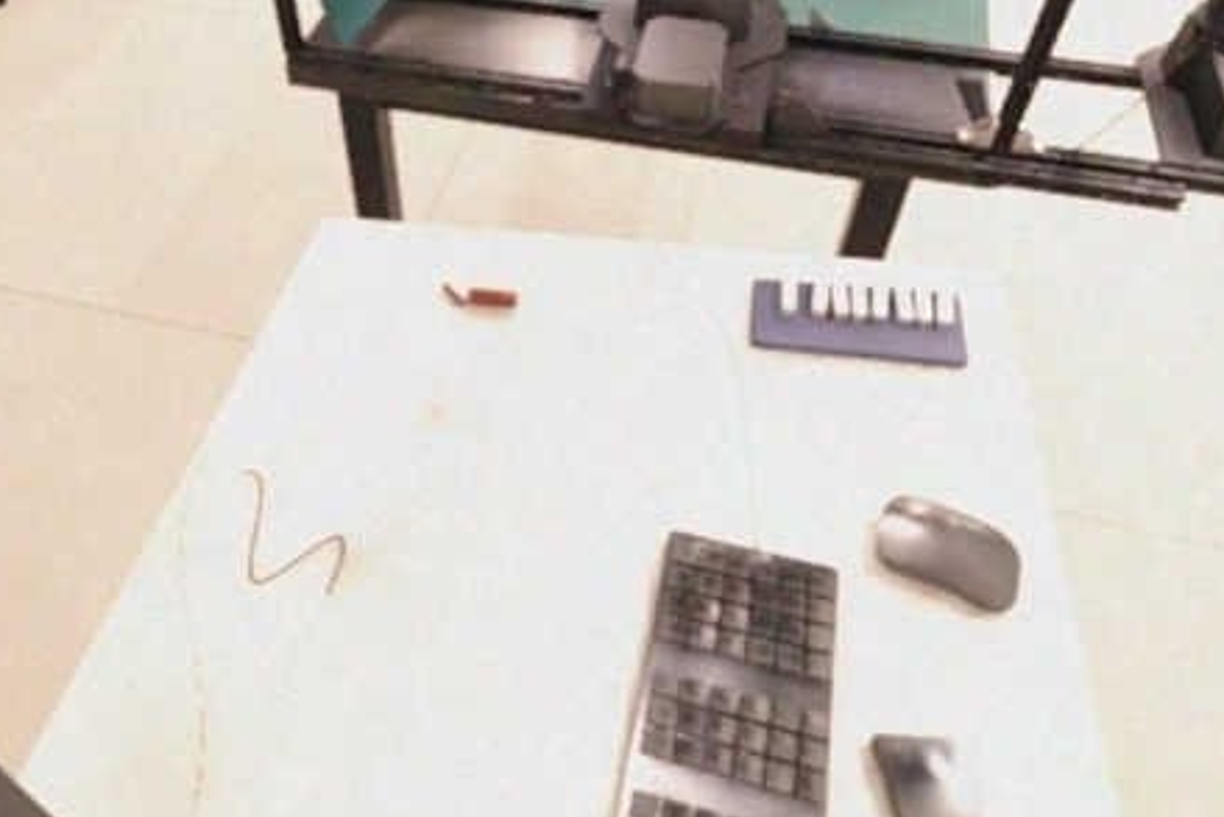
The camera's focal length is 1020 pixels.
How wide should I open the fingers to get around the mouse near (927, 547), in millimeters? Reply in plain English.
Maybe 59 mm.

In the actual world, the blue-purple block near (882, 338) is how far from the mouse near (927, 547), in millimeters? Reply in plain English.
About 209 mm apart.

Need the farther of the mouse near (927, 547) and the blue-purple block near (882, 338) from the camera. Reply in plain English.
I think the blue-purple block.

